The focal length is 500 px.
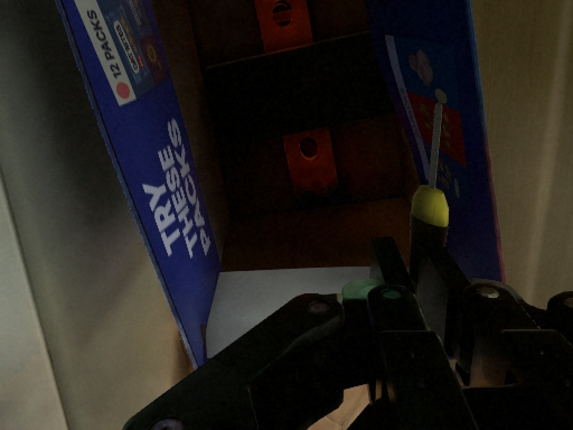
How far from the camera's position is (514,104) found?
0.429 meters

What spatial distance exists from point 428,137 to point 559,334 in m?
0.179

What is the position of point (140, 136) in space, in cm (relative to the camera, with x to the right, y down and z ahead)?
(-6.9, -3.7, 23.5)

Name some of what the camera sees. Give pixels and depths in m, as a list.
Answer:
- yellow screwdriver (424,224): 0.157 m

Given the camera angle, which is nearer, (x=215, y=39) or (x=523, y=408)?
(x=523, y=408)

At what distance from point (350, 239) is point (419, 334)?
293 mm

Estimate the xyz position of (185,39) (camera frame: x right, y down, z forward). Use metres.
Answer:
(-0.078, -0.135, 0.383)

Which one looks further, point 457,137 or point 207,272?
point 207,272

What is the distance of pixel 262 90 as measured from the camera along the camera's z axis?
1.317ft

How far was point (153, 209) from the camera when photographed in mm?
240

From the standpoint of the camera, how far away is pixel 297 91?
40.1 centimetres

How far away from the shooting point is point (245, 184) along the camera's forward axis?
46.0 centimetres

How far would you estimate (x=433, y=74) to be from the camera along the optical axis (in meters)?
0.229

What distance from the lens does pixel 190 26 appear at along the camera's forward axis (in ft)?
1.341

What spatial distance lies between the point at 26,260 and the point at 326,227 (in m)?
0.241

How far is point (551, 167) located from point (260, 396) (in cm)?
43.4

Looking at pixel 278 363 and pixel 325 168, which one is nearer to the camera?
pixel 278 363

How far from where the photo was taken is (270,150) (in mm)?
448
